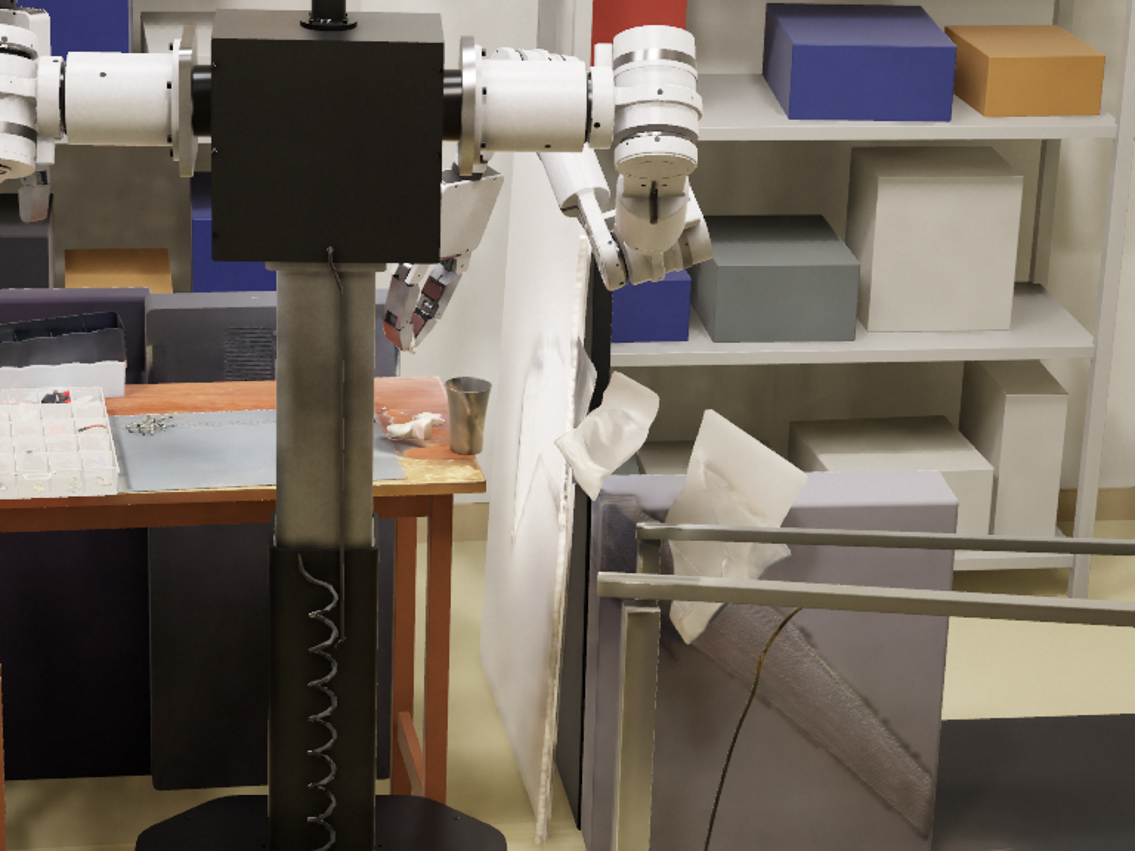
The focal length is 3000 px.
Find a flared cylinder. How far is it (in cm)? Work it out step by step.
Pixel: (464, 436)
Edges: (468, 377), (468, 454)
Apparent span = 454 - 377 = 77 px
True span ≈ 11.4 cm
Depth = focal length · true span / apparent span = 3000 · 11.4 / 77 = 444.2 cm
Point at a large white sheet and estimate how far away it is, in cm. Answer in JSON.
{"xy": [522, 684], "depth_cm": 498.3}
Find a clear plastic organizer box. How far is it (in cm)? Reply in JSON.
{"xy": [79, 458], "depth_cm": 414.9}
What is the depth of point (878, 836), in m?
4.722
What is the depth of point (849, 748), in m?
4.660
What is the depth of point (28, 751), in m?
4.887
